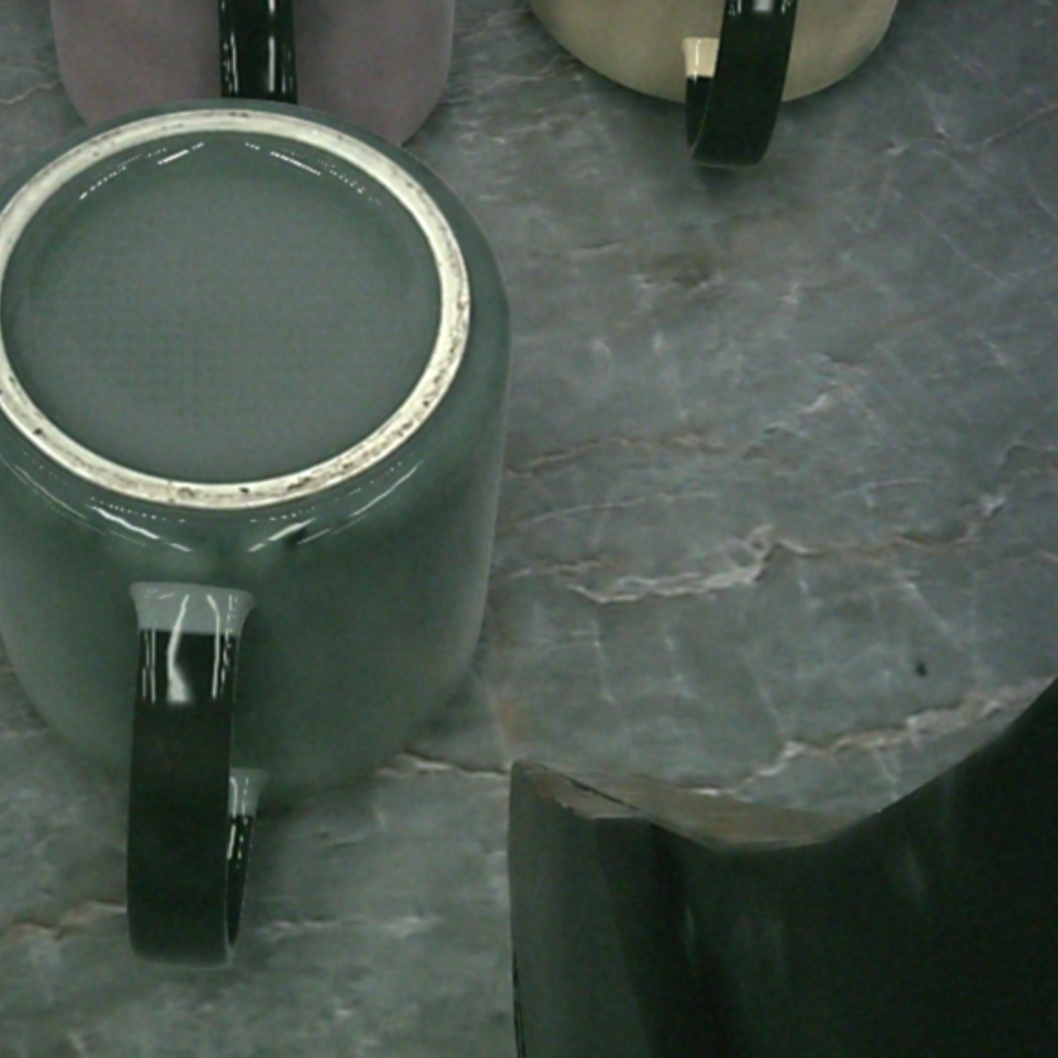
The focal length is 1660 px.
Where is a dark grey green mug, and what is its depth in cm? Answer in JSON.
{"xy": [210, 342], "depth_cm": 23.6}
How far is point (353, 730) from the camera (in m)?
0.272
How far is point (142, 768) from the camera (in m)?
0.228
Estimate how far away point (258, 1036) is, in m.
0.273
